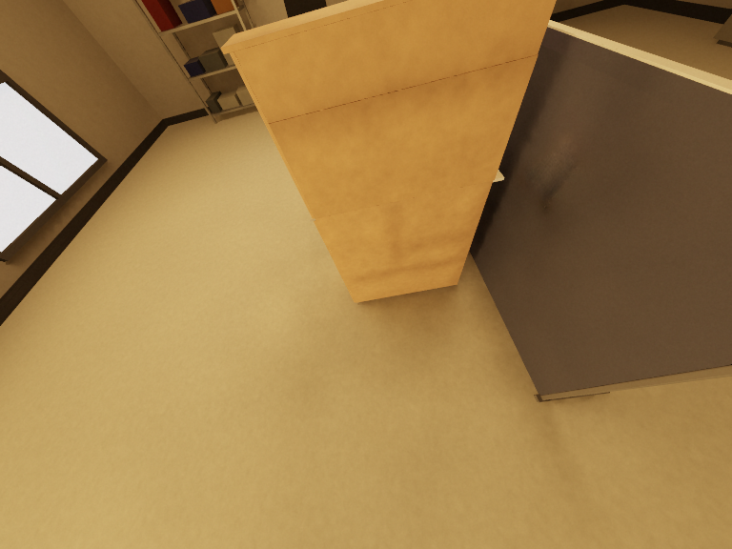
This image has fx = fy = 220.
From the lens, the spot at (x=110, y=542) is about 927 millimeters away.
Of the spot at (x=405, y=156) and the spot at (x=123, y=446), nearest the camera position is the spot at (x=405, y=156).
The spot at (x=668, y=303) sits 480 millimeters from the camera.
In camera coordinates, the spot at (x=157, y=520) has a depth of 939 millimeters.
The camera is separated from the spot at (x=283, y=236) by 1752 millimeters.
